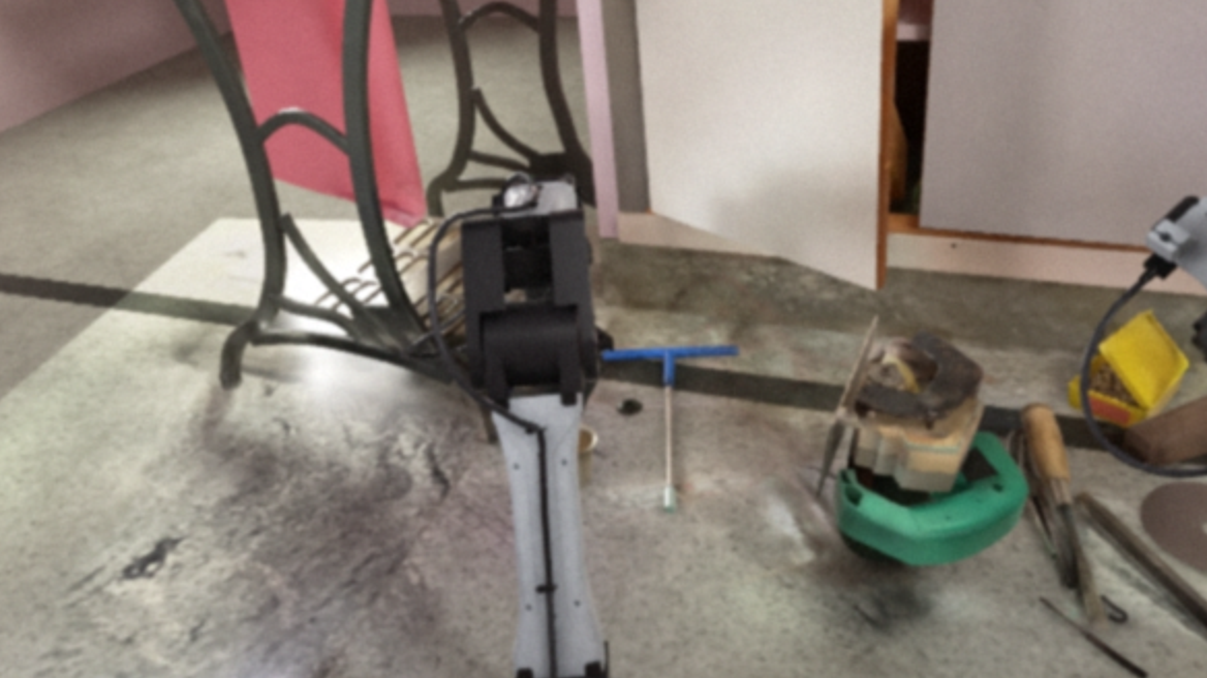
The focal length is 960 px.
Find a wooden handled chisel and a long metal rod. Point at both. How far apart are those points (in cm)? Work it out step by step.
Wooden handled chisel: at (1059, 476), depth ~ 94.3 cm
Long metal rod: at (1108, 517), depth ~ 92.9 cm
Offset in the image plane ~ 5.5 cm
Depth offset = 94.3 - 92.9 = 1.4 cm
Total distance = sqrt(offset in the image plane**2 + depth offset**2) = sqrt(5.5**2 + 1.4**2) = 5.7 cm
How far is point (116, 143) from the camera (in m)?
2.216
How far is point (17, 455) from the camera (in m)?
1.197
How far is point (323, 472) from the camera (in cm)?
111.5
